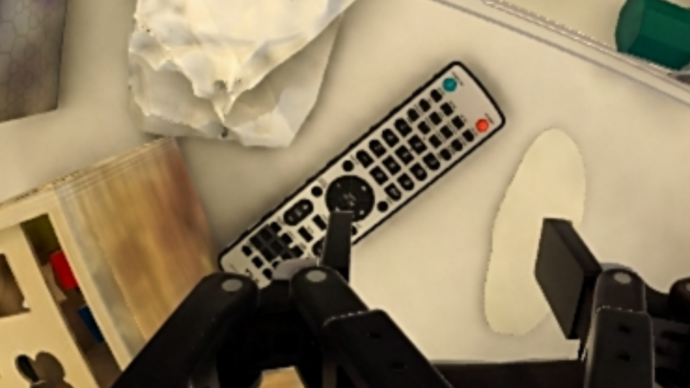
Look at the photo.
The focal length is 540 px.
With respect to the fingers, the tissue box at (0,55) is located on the left.
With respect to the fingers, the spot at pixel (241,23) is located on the left.
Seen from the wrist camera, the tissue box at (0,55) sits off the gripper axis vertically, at 0.048 meters up.
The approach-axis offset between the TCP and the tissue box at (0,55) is 0.126 meters.
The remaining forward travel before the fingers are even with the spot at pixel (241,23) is 0.131 meters.
